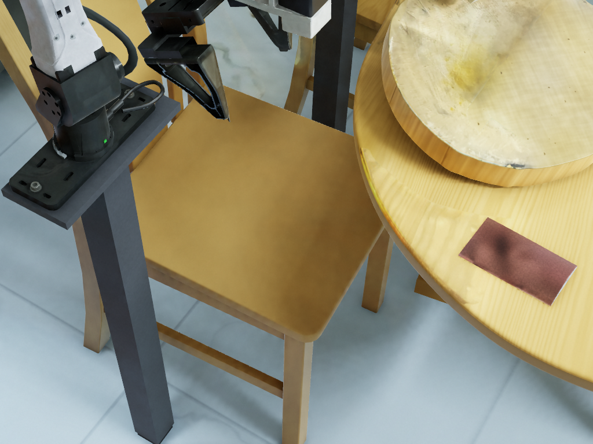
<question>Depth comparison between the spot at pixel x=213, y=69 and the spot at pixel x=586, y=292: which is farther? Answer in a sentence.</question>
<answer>It's the spot at pixel x=586, y=292.</answer>
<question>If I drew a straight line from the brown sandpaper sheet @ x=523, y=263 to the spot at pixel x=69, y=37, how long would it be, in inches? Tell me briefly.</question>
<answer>Estimated: 21.4 in.</answer>
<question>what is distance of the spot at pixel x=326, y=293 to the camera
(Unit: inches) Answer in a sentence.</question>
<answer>The camera is 57.0 in from the spot at pixel x=326, y=293.</answer>
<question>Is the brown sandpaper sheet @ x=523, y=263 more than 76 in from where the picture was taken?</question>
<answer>No</answer>
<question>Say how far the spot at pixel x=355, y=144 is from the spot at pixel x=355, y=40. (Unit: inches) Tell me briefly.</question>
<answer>Estimated: 49.2 in.</answer>
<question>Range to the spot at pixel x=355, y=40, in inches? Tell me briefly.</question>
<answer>94.6 in or so.</answer>
